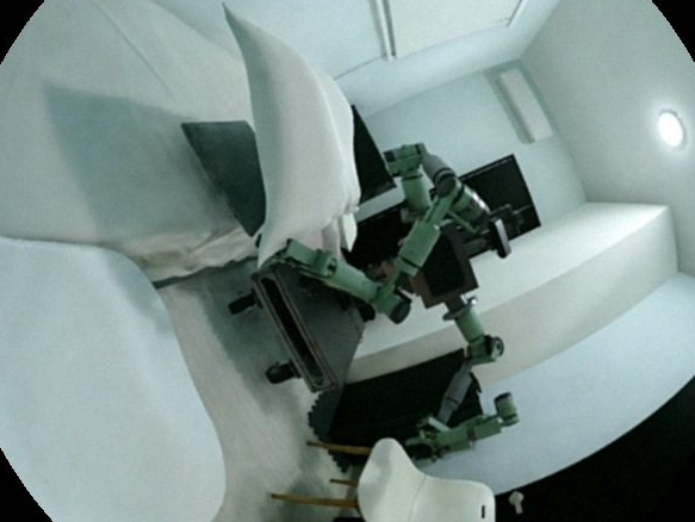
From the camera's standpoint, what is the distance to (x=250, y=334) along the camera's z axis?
1.164m

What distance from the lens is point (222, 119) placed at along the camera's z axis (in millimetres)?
722

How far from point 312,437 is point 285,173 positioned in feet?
4.401

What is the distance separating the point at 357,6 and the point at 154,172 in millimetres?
1324

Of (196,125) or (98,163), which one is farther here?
(196,125)

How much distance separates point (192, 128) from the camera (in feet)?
1.571

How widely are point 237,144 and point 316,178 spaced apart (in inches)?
14.89

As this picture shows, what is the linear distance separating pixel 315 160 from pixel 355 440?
144.9 cm

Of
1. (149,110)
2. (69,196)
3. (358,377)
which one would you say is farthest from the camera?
(358,377)

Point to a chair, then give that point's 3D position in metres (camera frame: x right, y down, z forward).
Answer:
[405,519], at (0.242, 1.081, 0.765)

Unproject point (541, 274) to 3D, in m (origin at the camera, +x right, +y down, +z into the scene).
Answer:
(1.270, 0.095, 1.476)

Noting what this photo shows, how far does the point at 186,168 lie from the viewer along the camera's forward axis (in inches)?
20.10

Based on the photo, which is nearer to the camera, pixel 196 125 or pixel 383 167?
pixel 196 125

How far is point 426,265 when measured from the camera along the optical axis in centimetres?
96.8

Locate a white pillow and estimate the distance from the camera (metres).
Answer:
(301, 119), 0.334 metres

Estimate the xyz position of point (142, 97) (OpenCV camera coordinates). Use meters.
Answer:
(-0.462, -0.365, 0.413)

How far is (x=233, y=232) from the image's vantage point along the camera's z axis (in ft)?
2.094

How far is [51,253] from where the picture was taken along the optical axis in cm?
20.5

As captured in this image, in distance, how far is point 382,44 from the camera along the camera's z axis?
1.397 metres
